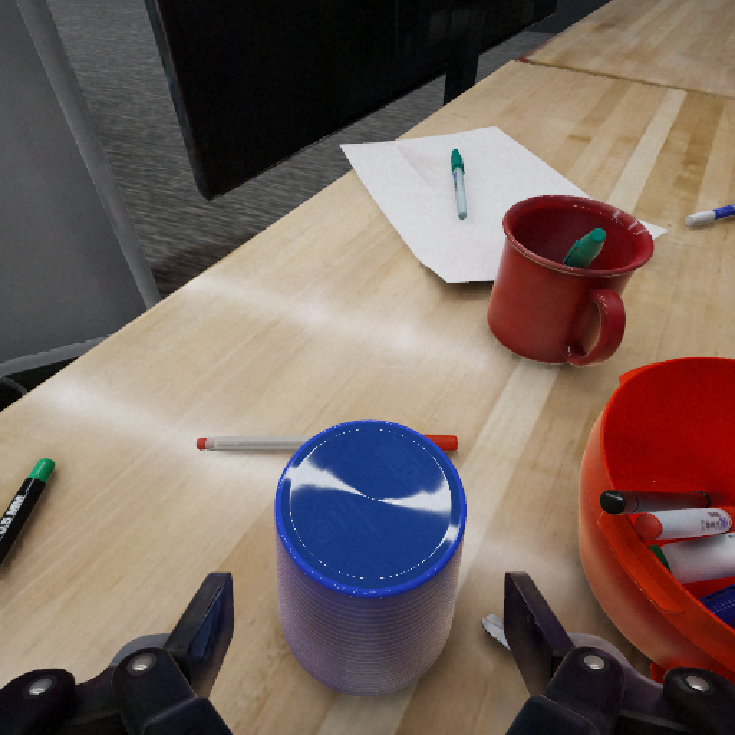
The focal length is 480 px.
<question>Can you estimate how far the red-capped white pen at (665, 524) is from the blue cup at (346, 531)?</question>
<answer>10.3cm.</answer>
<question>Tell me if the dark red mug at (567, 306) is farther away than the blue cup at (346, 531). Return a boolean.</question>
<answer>True</answer>
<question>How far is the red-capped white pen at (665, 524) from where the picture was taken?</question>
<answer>15.4cm.</answer>
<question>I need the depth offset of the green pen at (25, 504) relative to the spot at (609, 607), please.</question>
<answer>3.7cm.</answer>
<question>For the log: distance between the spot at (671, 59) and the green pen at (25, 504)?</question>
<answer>111.8cm.</answer>
